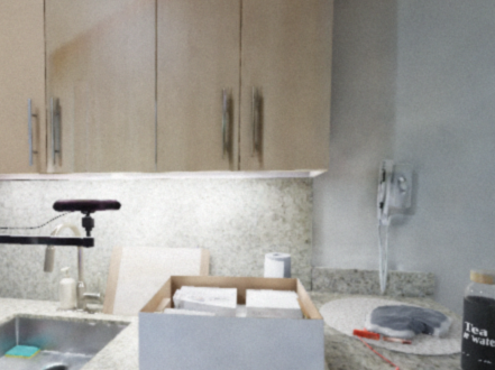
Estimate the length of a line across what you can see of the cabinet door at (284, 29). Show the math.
Physical size ≈ 27.8 cm
Endpoints: (241, 29), (332, 31)
Size in the image = sqrt((332 - 241)^2 + (31 - 29)^2) = 91 px
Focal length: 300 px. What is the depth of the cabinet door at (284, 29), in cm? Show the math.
Depth = focal length * physical size / size in the image = 300 * 27.8 / 91 = 91.6 cm
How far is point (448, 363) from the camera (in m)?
0.710
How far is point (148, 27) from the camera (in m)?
1.018
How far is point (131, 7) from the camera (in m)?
1.025
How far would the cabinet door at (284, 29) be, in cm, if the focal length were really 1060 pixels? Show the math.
Depth = focal length * physical size / size in the image = 1060 * 27.8 / 91 = 323.8 cm
